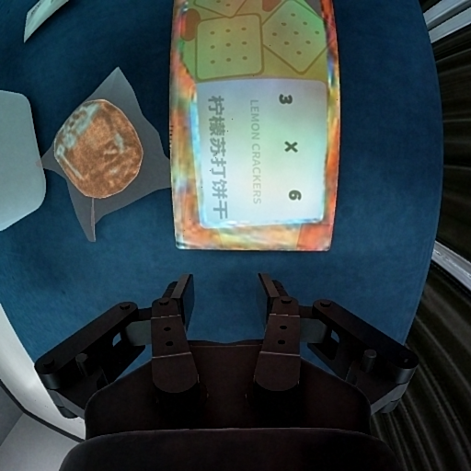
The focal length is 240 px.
Relative to where the gripper currently aims, the brown bread lies 83mm left and 80mm up.
The horizontal offset in the image from the tool tip to the surface at (x=105, y=18) is 108mm left.
For the TCP to aim directly at the surface at (x=31, y=209), the required in-plane correction is 187mm left and 54mm up.
